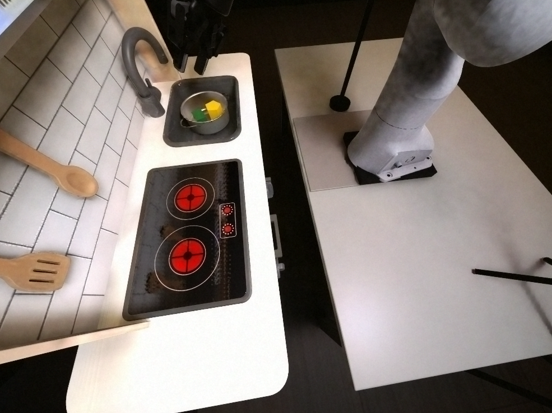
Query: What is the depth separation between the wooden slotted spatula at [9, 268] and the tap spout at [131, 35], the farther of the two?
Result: It's 18.0cm deeper.
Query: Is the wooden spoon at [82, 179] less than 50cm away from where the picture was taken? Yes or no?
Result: Yes.
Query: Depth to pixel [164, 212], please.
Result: Estimated at 36.0cm.
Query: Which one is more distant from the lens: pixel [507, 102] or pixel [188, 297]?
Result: Pixel [507, 102], I'd say.
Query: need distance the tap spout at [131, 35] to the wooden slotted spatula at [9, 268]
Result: Around 43.2cm.
